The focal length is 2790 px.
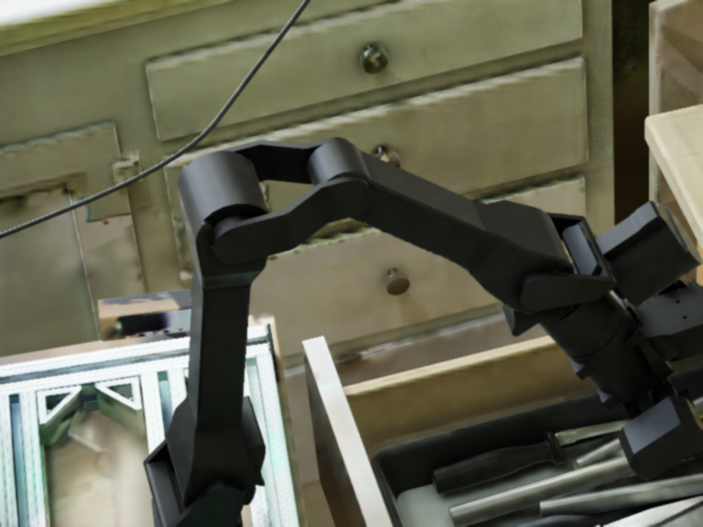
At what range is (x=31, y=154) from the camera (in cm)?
278.6

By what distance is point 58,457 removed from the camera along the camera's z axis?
2390 mm

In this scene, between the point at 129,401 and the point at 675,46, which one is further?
the point at 675,46

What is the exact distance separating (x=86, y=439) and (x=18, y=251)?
0.519 meters

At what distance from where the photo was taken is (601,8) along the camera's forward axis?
2879 millimetres

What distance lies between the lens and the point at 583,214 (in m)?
3.061

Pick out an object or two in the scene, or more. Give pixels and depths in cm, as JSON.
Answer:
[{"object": "long utensil", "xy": [632, 495], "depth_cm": 236.8}, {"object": "metal handled utensil", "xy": [514, 498], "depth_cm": 238.1}, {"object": "black handled utensil", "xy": [484, 472], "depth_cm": 240.9}]

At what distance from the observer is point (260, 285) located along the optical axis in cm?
299.9

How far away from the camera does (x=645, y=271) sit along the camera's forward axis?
210.8cm

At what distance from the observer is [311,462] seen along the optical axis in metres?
3.213

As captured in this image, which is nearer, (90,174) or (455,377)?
(455,377)

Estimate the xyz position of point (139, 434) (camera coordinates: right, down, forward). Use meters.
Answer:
(-0.182, 0.147, 2.399)

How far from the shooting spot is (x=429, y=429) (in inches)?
96.56

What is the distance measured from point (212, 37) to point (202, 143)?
0.444 feet

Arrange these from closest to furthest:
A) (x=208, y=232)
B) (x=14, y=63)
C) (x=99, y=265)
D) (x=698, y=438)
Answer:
1. (x=208, y=232)
2. (x=698, y=438)
3. (x=14, y=63)
4. (x=99, y=265)

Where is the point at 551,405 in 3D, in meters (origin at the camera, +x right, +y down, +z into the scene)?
(0.174, 0.124, 2.431)

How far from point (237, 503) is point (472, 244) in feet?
0.920

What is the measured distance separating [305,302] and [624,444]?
0.923 meters
